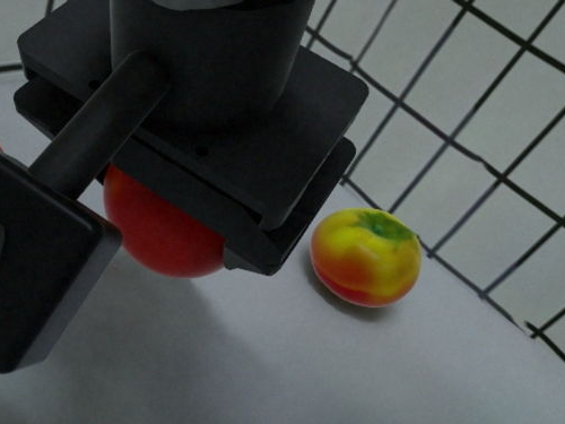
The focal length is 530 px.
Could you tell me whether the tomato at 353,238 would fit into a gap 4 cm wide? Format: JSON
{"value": false}
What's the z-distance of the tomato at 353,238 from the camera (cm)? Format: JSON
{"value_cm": 34.0}
